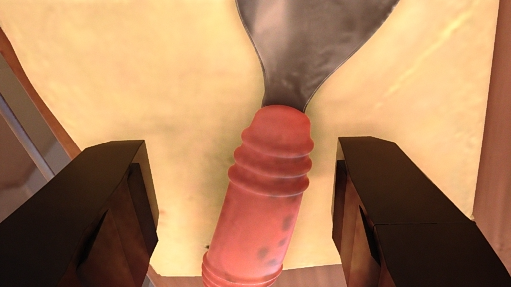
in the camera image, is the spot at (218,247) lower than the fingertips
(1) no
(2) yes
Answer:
2
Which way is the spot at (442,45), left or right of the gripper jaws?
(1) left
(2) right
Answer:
2
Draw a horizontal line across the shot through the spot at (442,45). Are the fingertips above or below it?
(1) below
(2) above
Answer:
1
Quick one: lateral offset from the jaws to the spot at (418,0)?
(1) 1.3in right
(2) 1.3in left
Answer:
1
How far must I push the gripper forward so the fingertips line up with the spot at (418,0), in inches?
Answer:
0.3in
